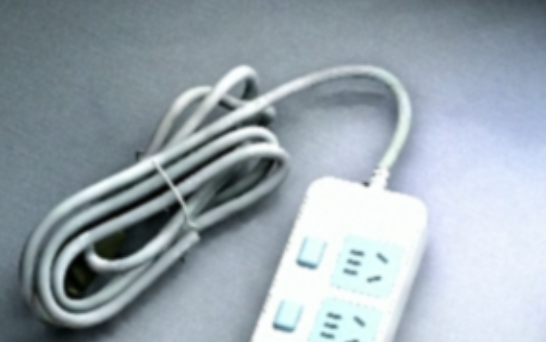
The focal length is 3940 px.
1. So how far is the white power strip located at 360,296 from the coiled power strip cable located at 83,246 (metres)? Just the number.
0.16
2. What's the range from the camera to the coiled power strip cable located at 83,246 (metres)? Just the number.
2.19
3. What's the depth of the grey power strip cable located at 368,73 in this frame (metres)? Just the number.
2.26
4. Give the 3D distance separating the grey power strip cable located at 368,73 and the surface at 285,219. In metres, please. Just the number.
0.10
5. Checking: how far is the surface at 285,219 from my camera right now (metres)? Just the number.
2.24
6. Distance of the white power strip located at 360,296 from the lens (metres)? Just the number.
2.17
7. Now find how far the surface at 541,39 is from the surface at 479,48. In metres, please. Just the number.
0.04
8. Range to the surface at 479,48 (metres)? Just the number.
2.29
